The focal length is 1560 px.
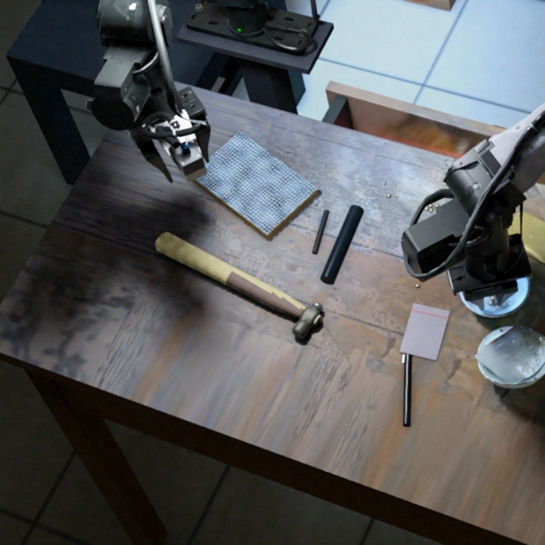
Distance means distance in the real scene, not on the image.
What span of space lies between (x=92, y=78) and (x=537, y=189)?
1015 mm

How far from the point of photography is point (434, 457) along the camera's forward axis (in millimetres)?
1948

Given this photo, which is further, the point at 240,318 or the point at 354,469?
the point at 240,318

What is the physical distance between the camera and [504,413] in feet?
6.444

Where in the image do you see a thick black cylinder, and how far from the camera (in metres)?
[344, 236], 2.121 metres

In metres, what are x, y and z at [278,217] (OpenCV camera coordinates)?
(0.008, -0.076, 2.164)

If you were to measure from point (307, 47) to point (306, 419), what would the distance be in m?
0.616

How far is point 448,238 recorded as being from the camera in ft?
6.006

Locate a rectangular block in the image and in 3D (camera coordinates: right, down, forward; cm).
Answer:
(235, 184), at (-5.3, -12.4, 220.6)

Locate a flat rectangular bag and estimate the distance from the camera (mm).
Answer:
(422, 335), 2041 mm

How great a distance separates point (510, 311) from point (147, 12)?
23.53 inches

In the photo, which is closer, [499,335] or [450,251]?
[450,251]

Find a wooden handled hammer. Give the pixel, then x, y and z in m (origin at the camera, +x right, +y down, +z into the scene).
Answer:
(288, 305), at (0.021, 0.044, 2.080)

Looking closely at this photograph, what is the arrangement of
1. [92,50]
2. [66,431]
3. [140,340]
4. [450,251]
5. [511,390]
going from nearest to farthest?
[450,251] → [511,390] → [140,340] → [66,431] → [92,50]

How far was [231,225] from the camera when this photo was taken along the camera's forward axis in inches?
86.16

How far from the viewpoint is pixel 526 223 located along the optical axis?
210.4 centimetres

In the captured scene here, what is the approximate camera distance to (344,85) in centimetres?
234.5

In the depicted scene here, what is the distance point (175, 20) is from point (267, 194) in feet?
2.621

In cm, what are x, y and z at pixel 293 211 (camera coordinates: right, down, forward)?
(2.9, -8.5, 216.6)

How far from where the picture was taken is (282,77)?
2.453 m

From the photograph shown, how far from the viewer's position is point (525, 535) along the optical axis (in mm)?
1874
